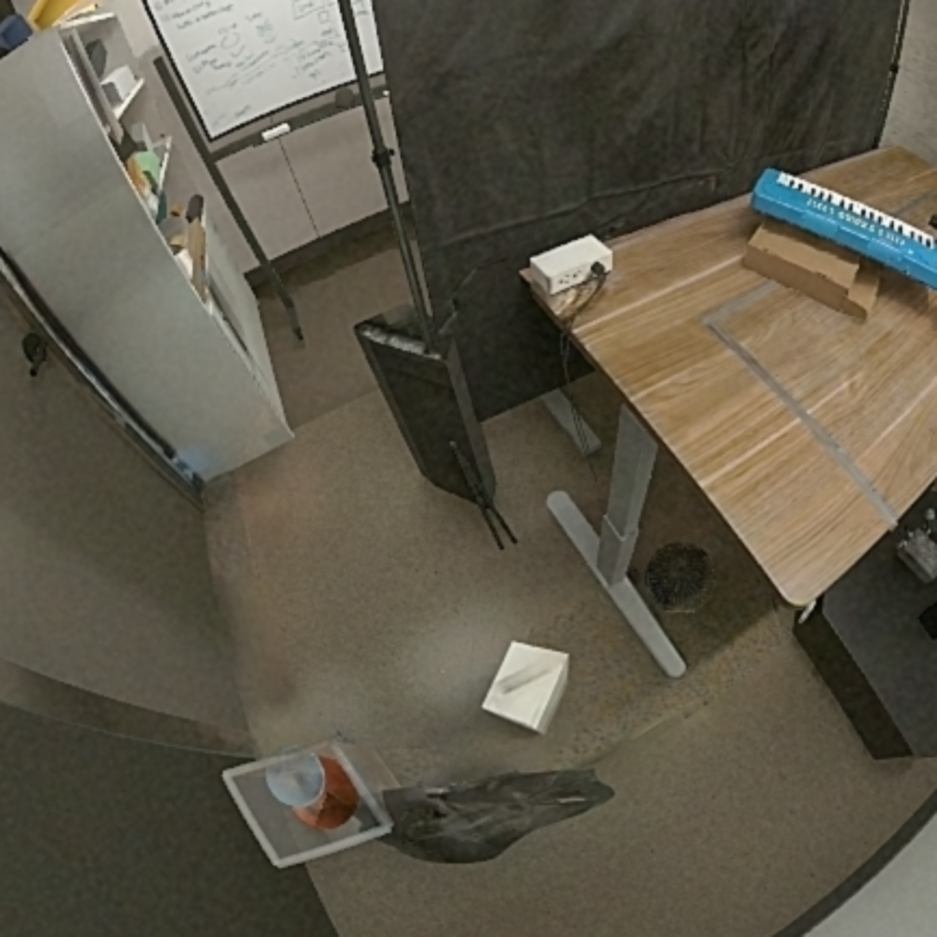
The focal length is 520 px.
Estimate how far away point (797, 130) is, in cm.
105.5
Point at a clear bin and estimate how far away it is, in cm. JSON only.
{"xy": [317, 790], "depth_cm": 93.6}
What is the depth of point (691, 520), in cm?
149.9
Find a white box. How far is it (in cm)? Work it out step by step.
Pixel: (565, 271)
Opposite edges: (536, 279), (609, 249)
Size in the image = √((609 − 536)² + (279 − 249)²) = 79 px
Actual size ≈ 14.9 cm
Distance from the camera = focal length × actual size / size in the image = 520 × 14.9 / 79 = 98.1 cm
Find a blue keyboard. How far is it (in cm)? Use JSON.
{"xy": [810, 198], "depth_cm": 82.4}
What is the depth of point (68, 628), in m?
0.777
